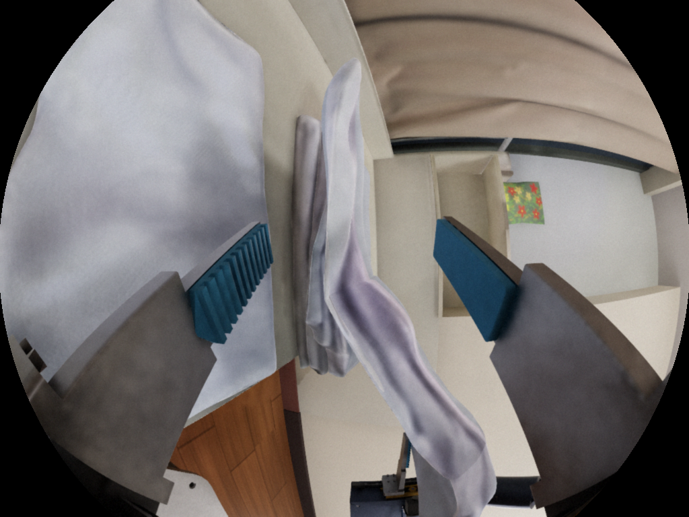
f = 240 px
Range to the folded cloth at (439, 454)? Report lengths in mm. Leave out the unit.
91
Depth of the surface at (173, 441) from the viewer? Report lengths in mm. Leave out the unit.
29
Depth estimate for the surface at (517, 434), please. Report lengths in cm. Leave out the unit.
74.9
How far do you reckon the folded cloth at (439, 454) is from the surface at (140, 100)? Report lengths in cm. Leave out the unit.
27.3
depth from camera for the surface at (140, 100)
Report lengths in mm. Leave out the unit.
87
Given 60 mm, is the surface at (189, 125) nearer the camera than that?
No
